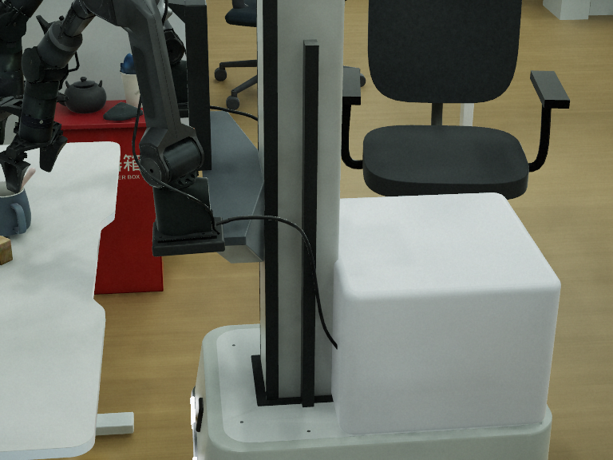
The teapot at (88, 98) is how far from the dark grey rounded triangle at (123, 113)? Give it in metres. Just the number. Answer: 0.12
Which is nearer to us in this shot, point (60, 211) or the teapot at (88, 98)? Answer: point (60, 211)
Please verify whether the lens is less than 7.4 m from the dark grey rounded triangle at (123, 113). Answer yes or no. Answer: Yes
